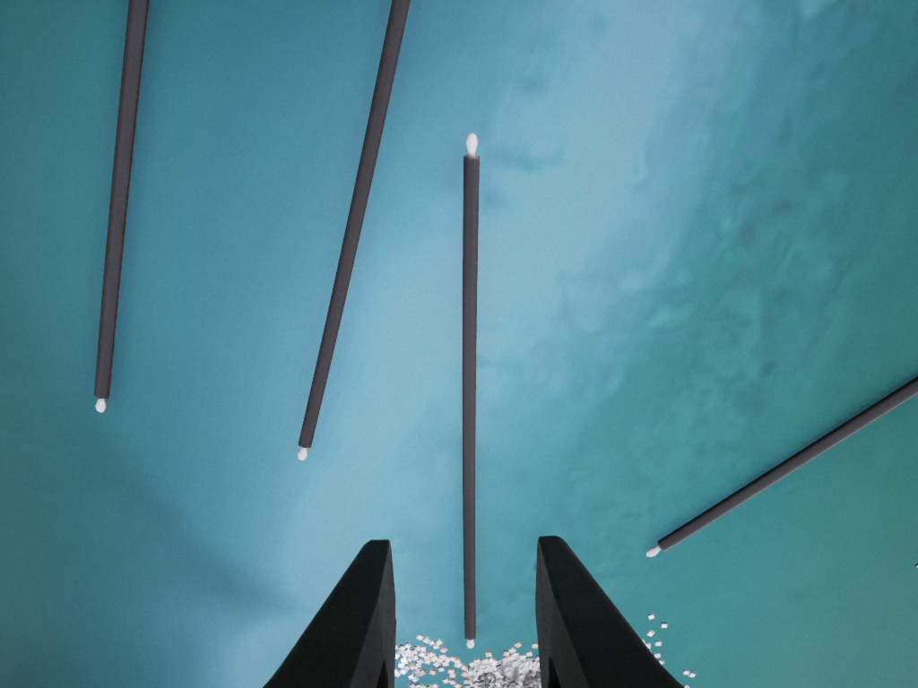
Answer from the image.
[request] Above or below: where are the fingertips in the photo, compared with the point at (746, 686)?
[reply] Above
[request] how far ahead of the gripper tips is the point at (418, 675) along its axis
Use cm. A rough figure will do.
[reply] 3 centimetres
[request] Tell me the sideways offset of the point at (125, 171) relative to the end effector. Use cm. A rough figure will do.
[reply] Left: 4 centimetres
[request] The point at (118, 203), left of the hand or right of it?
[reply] Left
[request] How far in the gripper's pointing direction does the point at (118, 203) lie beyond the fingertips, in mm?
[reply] 24 millimetres
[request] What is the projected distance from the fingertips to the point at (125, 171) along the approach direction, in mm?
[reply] 25 millimetres
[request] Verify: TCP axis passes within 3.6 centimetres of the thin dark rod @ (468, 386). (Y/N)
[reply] Y
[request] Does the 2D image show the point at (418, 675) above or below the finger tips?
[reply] Below
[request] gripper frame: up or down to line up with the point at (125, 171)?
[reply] Up
